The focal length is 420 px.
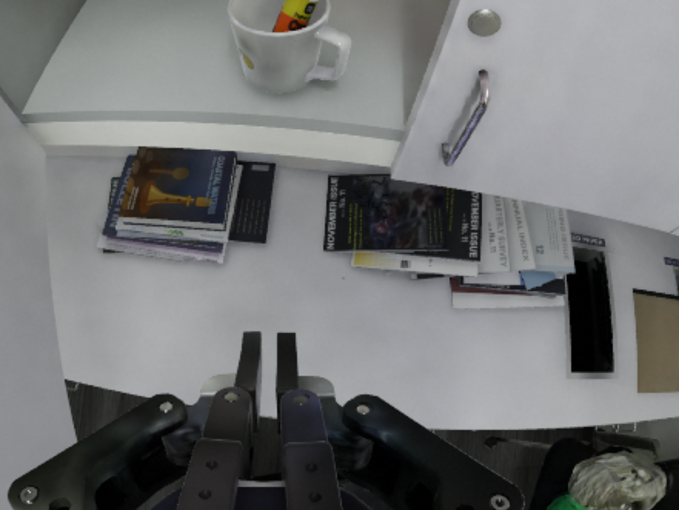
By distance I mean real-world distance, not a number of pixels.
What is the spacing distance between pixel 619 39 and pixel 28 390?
54.5 centimetres

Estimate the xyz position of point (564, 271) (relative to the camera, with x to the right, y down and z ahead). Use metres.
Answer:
(0.522, 0.036, 0.882)

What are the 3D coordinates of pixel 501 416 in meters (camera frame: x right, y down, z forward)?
(0.370, 0.354, 0.850)

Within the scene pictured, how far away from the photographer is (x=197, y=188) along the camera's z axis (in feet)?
2.85

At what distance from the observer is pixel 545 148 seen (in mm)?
378

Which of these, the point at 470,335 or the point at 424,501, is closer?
the point at 424,501

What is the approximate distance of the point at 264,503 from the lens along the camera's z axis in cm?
8.4

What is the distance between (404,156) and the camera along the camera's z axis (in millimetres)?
419

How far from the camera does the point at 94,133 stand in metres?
0.41

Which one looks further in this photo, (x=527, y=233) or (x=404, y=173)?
(x=527, y=233)

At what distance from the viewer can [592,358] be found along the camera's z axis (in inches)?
45.65

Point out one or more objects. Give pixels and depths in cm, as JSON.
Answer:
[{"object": "white mug", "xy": [299, 56], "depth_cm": 35.3}, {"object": "dark magazine", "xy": [404, 216], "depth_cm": 93.2}]

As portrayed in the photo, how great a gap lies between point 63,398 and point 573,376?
103.1cm

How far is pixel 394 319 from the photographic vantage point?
2.954ft

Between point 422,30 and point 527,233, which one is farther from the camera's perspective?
point 527,233

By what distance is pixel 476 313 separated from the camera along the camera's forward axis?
927 millimetres

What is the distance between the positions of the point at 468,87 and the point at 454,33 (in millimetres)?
59

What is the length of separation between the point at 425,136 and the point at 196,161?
2.151ft
